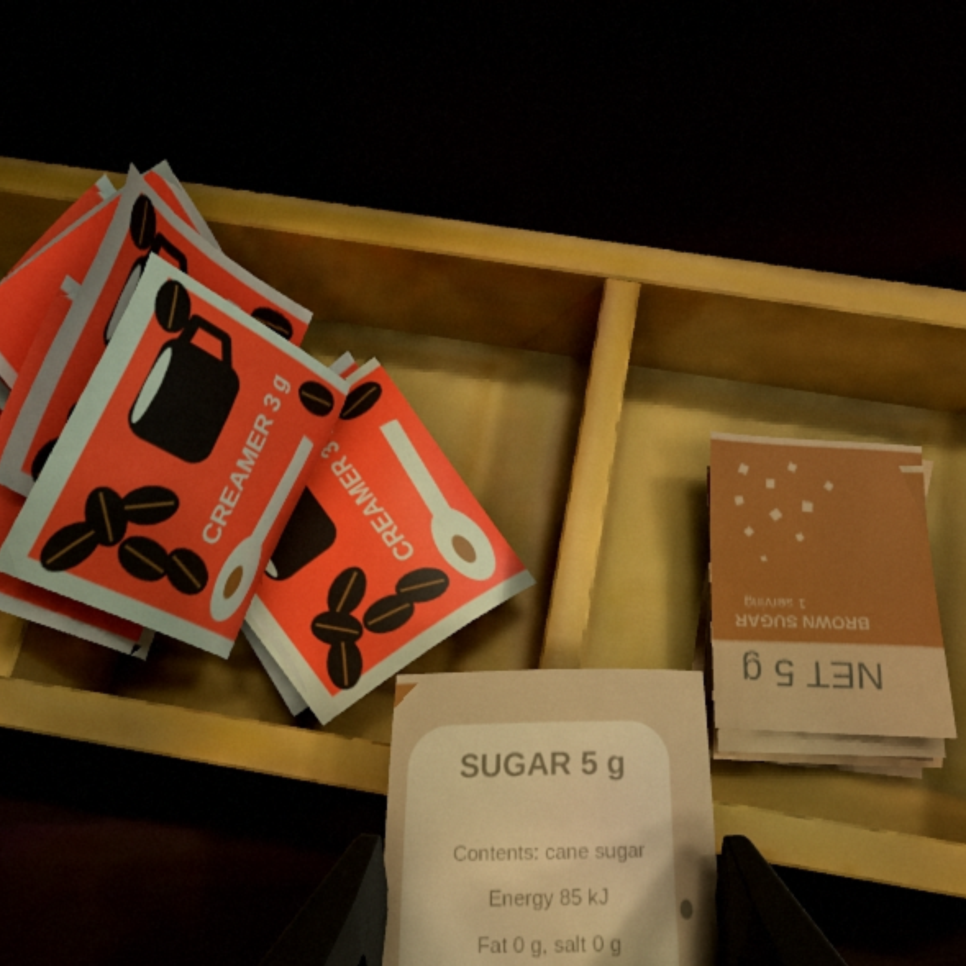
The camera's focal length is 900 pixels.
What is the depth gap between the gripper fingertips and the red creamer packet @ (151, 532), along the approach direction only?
6 cm along the approach axis.
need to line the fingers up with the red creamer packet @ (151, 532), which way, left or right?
That's left.
